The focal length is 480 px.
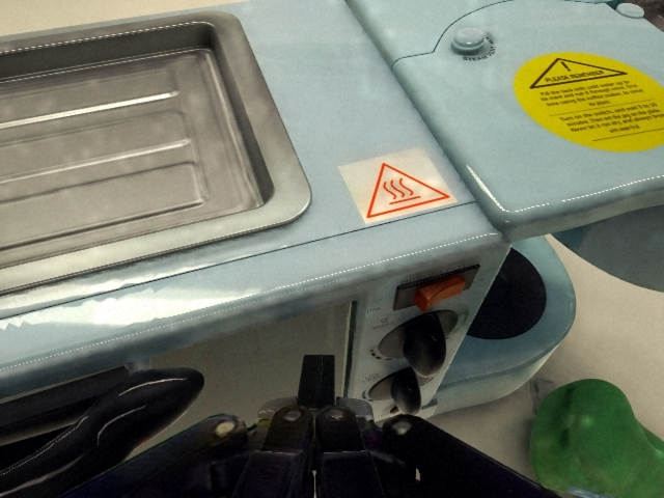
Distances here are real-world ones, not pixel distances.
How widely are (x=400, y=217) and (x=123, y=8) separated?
2.132 ft

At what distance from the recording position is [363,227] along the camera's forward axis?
162 mm

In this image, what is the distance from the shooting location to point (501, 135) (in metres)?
0.183

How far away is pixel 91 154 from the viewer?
0.194 meters

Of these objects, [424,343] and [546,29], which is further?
[546,29]

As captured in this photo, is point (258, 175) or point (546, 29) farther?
point (546, 29)

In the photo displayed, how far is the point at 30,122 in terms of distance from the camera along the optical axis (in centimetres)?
20.6

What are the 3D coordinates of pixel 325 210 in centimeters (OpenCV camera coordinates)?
(-0.2, -1.3, 16.7)

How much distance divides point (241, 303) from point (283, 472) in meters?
0.053

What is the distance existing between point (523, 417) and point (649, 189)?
0.207 metres

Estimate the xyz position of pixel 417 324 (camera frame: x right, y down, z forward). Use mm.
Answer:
(34, 30, 190)

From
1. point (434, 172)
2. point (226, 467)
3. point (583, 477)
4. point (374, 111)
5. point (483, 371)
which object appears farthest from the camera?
point (483, 371)

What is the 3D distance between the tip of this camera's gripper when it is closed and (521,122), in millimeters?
126

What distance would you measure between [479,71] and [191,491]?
19.0 centimetres

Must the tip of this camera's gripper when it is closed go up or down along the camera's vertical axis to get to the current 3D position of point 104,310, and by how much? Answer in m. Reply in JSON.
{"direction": "up", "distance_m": 0.031}

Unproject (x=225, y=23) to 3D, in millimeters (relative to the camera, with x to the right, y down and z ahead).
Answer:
(-52, -110, 234)

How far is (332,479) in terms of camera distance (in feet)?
0.348

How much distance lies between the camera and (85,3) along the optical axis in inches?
25.77

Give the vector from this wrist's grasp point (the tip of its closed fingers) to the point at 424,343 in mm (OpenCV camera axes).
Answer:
(41, -12, 5)

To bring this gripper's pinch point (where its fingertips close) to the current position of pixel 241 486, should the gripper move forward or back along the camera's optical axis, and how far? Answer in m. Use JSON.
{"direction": "back", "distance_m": 0.079}

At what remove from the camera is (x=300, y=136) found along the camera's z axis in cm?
18.9

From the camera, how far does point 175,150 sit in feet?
0.646

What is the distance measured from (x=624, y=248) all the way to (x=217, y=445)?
190 millimetres

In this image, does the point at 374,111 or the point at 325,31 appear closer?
the point at 374,111

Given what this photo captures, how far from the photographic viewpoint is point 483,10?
0.780 feet

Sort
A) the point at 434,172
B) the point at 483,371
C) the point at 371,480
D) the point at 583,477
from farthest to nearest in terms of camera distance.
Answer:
the point at 483,371, the point at 583,477, the point at 434,172, the point at 371,480

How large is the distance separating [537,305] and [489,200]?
0.632 ft
